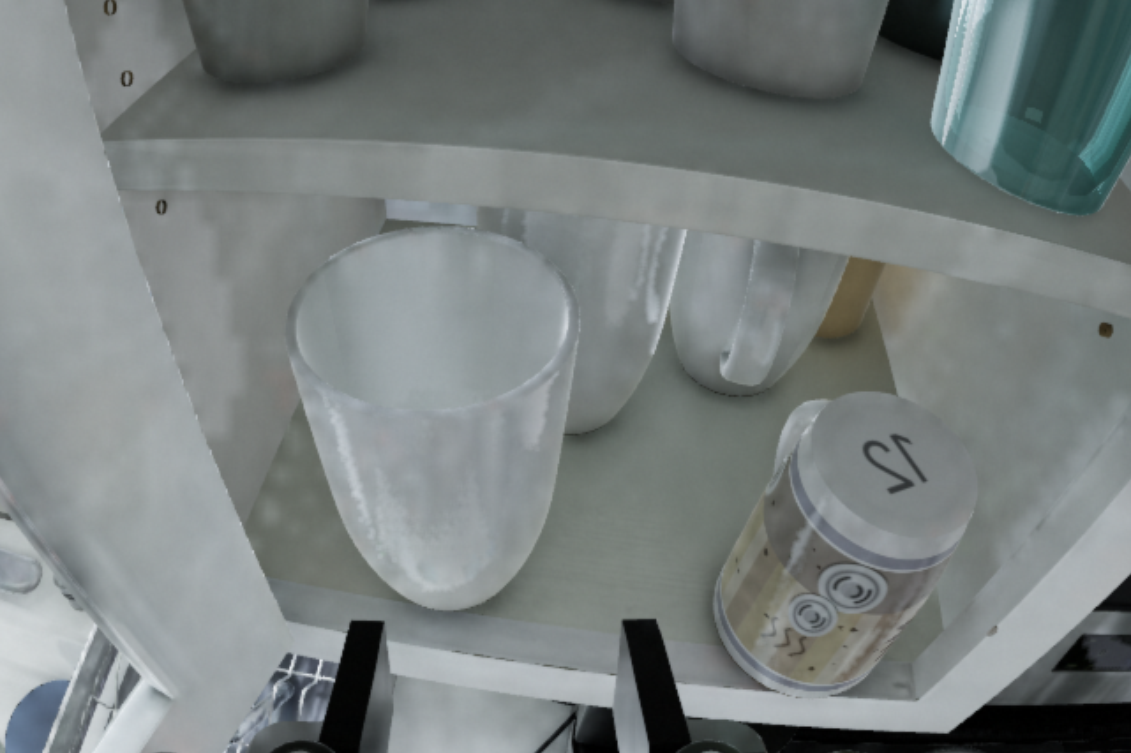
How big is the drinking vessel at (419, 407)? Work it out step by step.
Physical size ≈ 13.9 cm
Endpoints: (392, 586), (447, 226)
Size in pixels = sqrt((447 - 392)^2 + (586 - 226)^2) = 364 px
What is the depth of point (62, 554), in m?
0.176
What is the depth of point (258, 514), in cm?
37.3
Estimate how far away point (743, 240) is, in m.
0.337
